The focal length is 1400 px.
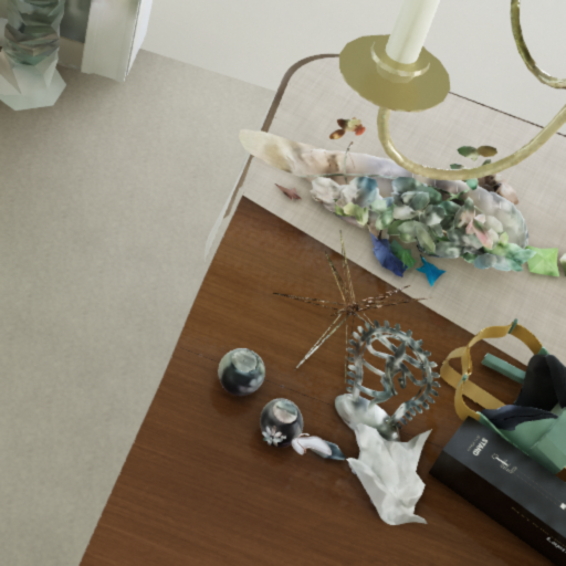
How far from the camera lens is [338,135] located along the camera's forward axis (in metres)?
2.30

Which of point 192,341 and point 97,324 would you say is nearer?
point 192,341

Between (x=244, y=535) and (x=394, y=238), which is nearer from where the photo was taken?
(x=244, y=535)

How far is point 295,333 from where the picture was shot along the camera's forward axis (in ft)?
7.06

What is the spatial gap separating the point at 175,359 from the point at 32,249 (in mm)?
1211

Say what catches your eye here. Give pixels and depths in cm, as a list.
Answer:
- round ornament [238,383]: 201.3 cm
- artificial foliage arrangement [384,208]: 226.9 cm
- vr headset [533,430]: 202.5 cm
- dark blue crumpled decoration [389,259]: 227.3 cm
- crumpled white tissue [398,489]: 198.3 cm
- long black box [528,516]: 196.7 cm

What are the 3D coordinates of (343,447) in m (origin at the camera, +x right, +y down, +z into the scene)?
(0.088, 0.240, 2.038)

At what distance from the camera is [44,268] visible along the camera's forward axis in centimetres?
316.2

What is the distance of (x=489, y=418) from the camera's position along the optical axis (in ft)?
6.71

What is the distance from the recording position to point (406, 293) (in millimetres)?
2258

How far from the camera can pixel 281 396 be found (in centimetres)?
207.0

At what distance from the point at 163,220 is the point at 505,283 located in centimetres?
121.5

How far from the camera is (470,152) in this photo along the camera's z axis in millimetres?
2320

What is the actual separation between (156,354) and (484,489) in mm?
1234

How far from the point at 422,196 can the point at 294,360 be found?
34.8 centimetres

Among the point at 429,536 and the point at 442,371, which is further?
the point at 442,371

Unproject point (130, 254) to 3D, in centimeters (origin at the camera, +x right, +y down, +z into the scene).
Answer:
(-35.3, -6.6, 324.4)

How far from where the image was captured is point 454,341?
87.37 inches
